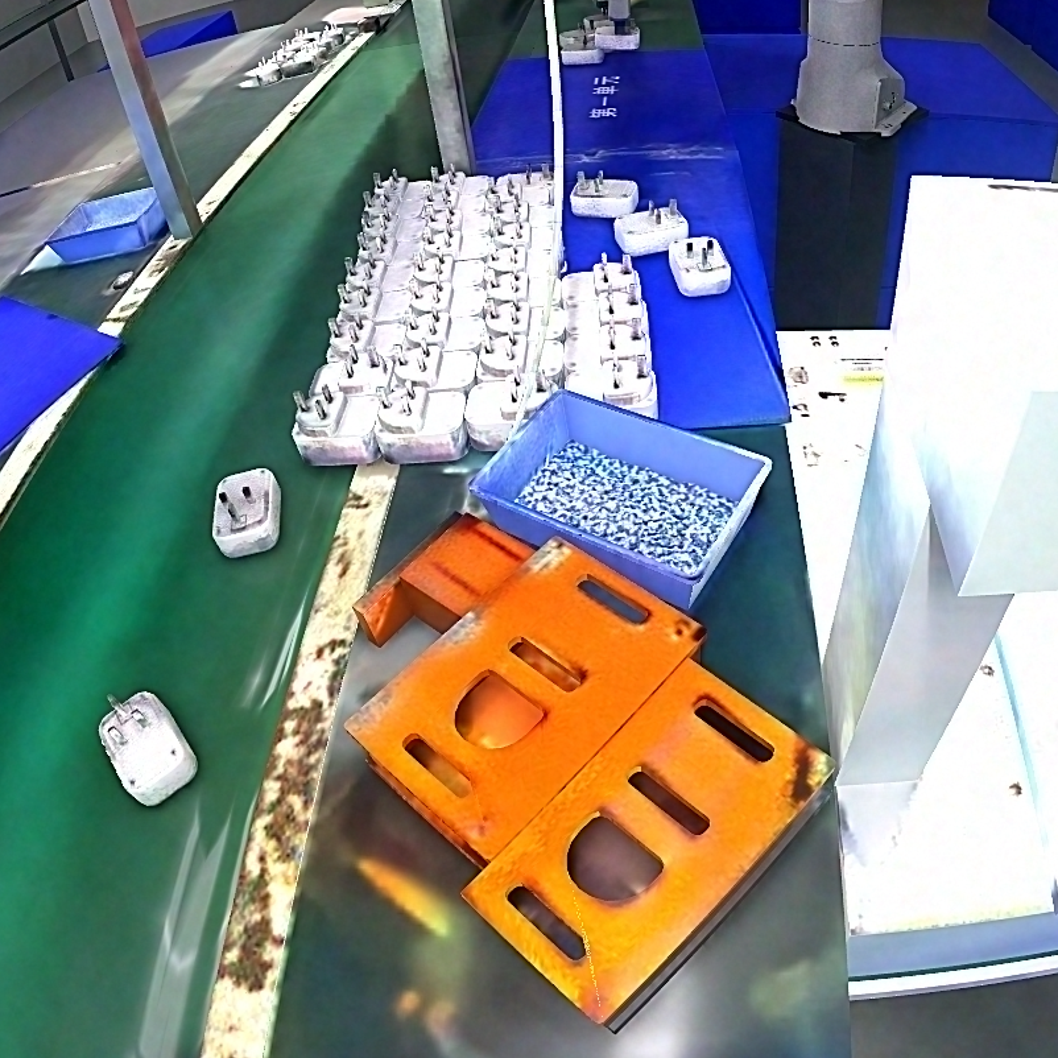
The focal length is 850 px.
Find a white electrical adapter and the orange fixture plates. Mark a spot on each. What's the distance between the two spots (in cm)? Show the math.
White electrical adapter: at (695, 276), depth ≈ 85.2 cm
Orange fixture plates: at (532, 724), depth ≈ 54.1 cm
Gap across the image ≈ 40.8 cm
Depth gap = 85.2 − 54.1 = 31.1 cm
Total distance = √(gap across the image² + depth gap²) = √(40.8² + 31.1²) = 51.3 cm
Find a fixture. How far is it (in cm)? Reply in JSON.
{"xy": [611, 859], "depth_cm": 47.1}
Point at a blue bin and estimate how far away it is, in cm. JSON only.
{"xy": [623, 428], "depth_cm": 68.9}
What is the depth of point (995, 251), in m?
0.272
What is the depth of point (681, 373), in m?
0.788
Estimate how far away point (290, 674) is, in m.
0.611
